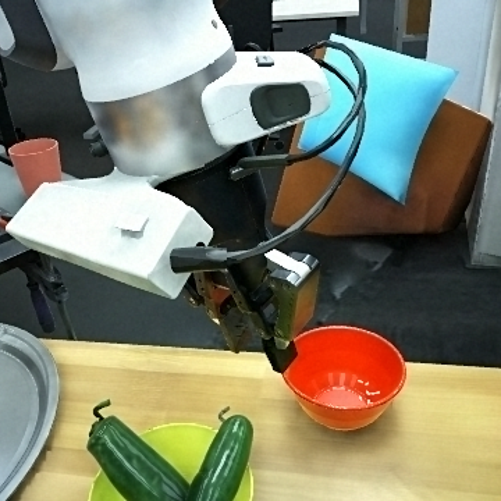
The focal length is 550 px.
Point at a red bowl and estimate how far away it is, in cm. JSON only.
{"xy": [355, 395], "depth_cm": 52.8}
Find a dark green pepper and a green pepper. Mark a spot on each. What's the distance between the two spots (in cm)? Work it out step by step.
Dark green pepper: pixel (231, 447), depth ~ 40.2 cm
Green pepper: pixel (128, 451), depth ~ 40.6 cm
Difference in the image plane ~ 7.6 cm
Depth difference = 40.6 - 40.2 = 0.4 cm
Straight-line distance = sqrt(difference in the image plane**2 + depth difference**2) = sqrt(7.6**2 + 0.4**2) = 7.6 cm
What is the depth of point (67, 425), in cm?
52.9
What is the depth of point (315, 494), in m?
0.443
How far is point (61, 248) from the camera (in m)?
0.281
